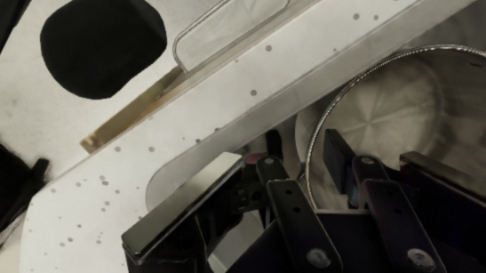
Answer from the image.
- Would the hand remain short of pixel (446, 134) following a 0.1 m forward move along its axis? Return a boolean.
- False
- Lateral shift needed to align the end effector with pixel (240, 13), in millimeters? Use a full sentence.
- Centering the tool tip on pixel (240, 13) calls for a sideways translation of 42 mm to the left.
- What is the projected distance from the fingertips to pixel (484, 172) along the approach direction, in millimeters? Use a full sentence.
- Along the gripper's pointing direction, pixel (484, 172) lies ahead of the fingertips by 5 mm.
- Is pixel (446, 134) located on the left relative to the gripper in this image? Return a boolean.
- False
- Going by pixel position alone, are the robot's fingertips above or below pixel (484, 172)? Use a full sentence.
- In the image, the robot's fingertips are above pixel (484, 172).
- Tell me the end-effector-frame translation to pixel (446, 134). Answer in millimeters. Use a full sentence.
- The hand-frame displacement from the fingertips to pixel (446, 134) is 118 mm to the right, 11 mm down and 42 mm forward.
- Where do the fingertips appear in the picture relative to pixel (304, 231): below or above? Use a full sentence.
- The fingertips appear above pixel (304, 231) in the picture.
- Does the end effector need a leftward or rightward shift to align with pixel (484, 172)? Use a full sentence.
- To center on pixel (484, 172), the arm must translate right.
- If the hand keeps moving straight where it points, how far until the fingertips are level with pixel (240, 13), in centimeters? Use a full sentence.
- The axial distance from the jaws to pixel (240, 13) is 10.6 cm.
